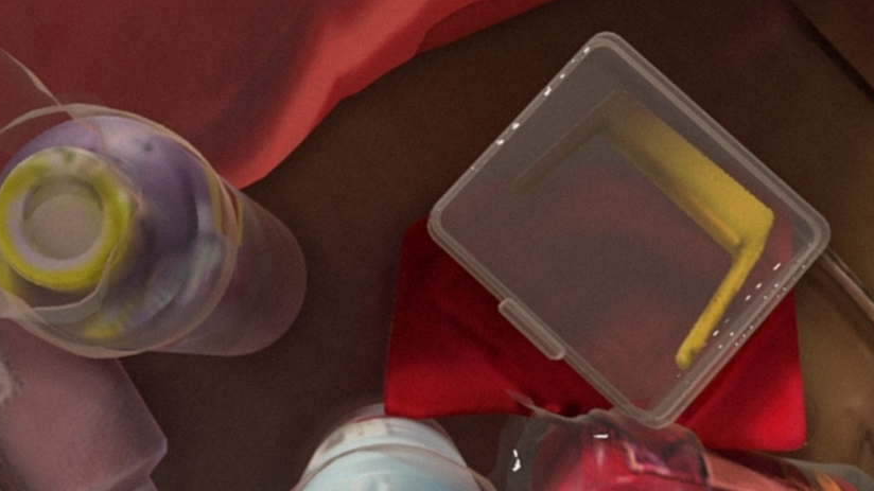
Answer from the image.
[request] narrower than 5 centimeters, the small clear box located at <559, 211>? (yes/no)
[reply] No
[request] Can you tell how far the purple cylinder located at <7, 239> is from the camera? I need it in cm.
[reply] 11.9 centimeters
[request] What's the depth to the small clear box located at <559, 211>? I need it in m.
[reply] 0.184 meters
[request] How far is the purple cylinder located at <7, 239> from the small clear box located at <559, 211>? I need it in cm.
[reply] 13.6 centimeters
